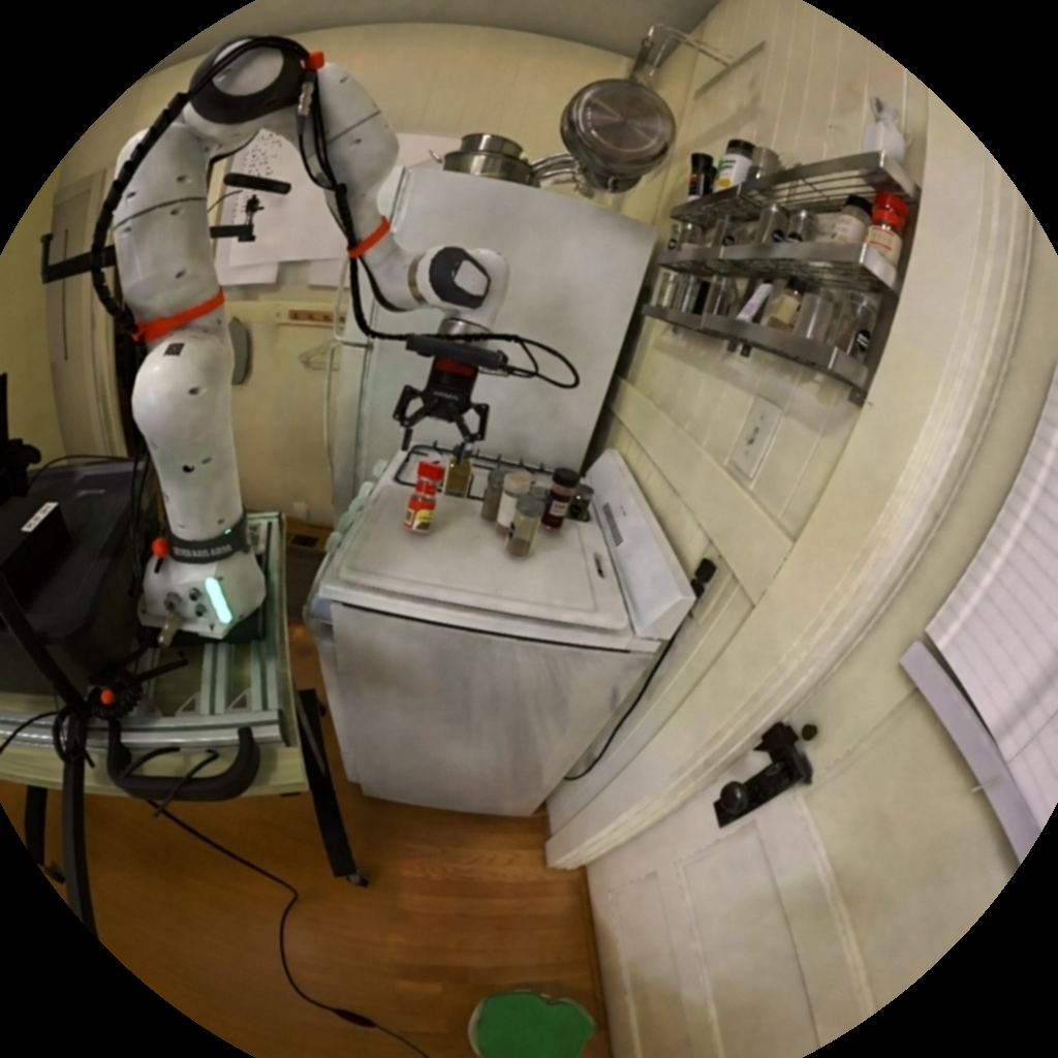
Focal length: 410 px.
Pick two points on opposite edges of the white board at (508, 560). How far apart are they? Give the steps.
True size ≈ 44.9 cm
Edge pixels: (354, 530), (616, 582)
Size in pixels = √((616 - 354)² + (582 - 530)²) = 267 px
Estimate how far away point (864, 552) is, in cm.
32.4
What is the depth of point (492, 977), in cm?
62.9
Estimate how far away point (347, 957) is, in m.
0.58
